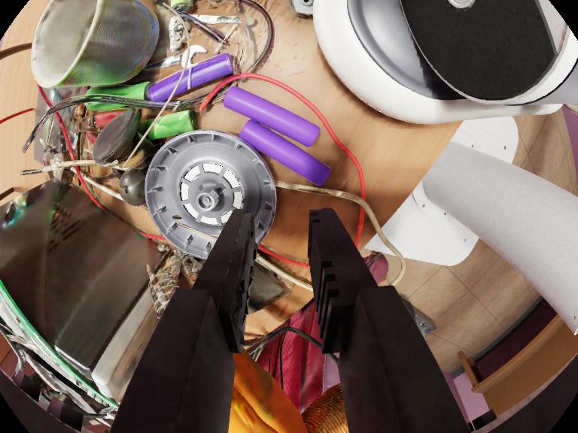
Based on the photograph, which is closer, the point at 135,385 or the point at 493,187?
the point at 135,385

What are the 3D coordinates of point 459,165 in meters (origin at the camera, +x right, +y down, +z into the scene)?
(0.358, -0.108, 0.390)

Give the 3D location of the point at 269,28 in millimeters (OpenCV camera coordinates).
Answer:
(-13, -130, 124)

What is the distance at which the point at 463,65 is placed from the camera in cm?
6.4

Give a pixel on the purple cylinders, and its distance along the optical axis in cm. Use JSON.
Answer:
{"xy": [291, 124], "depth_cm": 14.4}

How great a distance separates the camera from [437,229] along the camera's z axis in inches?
23.42

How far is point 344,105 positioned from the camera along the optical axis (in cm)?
15.1

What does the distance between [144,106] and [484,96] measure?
19.9cm

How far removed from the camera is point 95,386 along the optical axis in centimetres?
9.2

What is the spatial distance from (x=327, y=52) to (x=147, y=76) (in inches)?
5.49

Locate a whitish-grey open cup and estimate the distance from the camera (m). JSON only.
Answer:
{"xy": [118, 35], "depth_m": 0.083}

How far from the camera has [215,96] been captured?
0.473ft

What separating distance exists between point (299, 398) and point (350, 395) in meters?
0.595

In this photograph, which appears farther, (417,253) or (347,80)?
(417,253)

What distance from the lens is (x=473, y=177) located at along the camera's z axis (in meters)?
0.343

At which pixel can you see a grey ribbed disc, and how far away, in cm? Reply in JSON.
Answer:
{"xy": [209, 186], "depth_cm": 16.6}

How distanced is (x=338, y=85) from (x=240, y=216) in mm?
133

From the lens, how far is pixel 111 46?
0.273 ft

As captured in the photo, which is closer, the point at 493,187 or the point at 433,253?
the point at 493,187

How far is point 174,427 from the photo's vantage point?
0.014m
